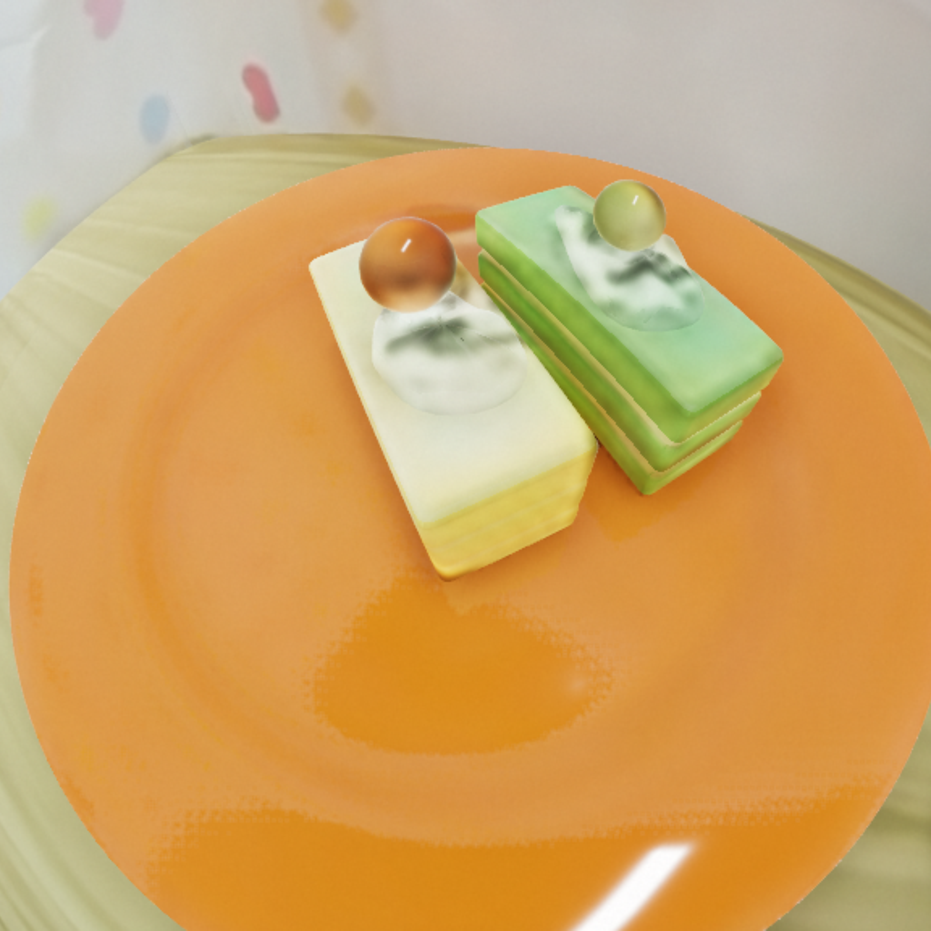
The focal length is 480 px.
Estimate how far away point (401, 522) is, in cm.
8.9
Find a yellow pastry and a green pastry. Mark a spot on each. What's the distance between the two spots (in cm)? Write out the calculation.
Yellow pastry: pixel (435, 341), depth ≈ 6.6 cm
Green pastry: pixel (642, 385), depth ≈ 7.1 cm
Offset in the image plane ≈ 3.3 cm
Depth offset = 7.1 - 6.6 = 0.5 cm
Distance = √(offset in the image plane² + depth offset²) = √(3.3² + 0.5²) = 3.3 cm
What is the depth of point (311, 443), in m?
0.100
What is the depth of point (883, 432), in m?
0.078
